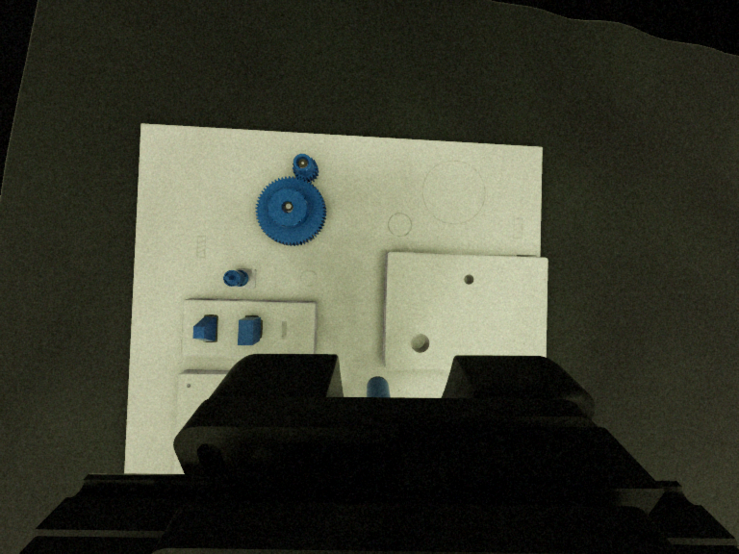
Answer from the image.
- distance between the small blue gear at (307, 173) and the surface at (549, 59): 27.5cm
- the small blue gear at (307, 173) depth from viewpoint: 21.8cm
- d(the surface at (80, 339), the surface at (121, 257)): 8.5cm
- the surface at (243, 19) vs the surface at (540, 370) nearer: the surface at (540, 370)
